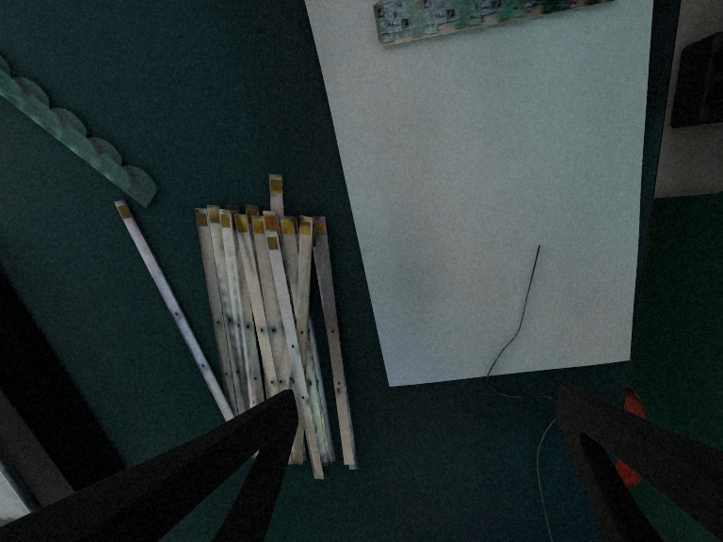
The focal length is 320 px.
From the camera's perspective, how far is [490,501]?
30.2 cm

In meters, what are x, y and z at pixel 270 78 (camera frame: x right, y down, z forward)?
(-0.055, -0.125, 0.217)

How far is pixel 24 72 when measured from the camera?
0.802ft

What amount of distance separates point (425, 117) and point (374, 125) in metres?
0.035

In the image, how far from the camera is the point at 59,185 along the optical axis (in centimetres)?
26.7

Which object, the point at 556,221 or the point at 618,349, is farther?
the point at 618,349

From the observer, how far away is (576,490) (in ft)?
0.926

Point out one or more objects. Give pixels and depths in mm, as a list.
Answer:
- white sheet [481,104]: 195 mm
- white strip [276,269]: 246 mm
- single green board strip [34,94]: 245 mm

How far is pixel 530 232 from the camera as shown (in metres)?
0.213

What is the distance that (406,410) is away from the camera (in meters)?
0.283

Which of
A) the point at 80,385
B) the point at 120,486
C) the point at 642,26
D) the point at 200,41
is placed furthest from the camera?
the point at 80,385

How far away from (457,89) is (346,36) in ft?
0.246

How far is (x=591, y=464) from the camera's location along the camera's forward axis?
0.078m

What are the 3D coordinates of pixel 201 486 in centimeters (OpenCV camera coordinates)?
(-3.2, 4.4, 7.1)

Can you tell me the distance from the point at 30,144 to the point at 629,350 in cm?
47.3

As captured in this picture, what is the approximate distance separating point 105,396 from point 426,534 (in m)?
0.343

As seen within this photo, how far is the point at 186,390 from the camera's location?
0.313m

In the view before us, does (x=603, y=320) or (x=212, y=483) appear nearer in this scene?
(x=212, y=483)
